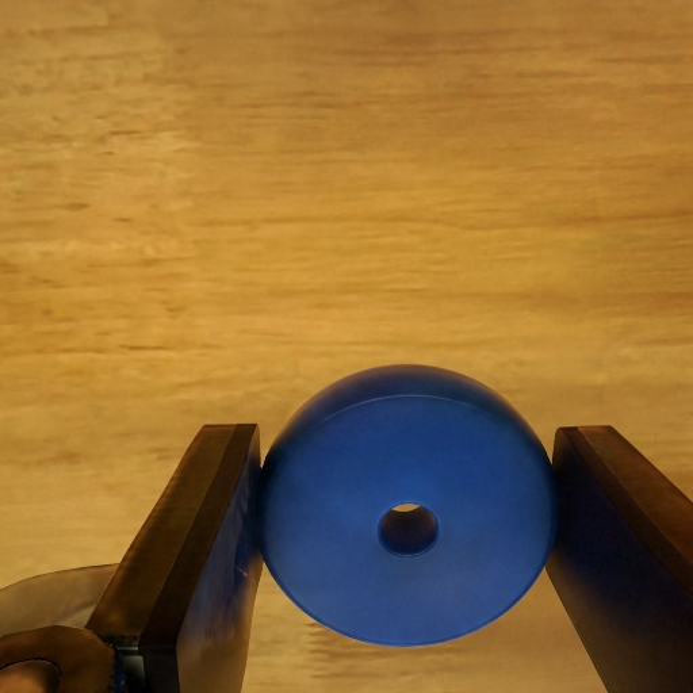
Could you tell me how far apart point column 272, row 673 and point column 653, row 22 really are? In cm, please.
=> 19.6 centimetres
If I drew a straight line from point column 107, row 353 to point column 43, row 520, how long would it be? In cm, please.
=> 5.3 centimetres
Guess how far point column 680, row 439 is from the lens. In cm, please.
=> 15.5 centimetres
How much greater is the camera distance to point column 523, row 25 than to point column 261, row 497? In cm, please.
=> 5.5 centimetres
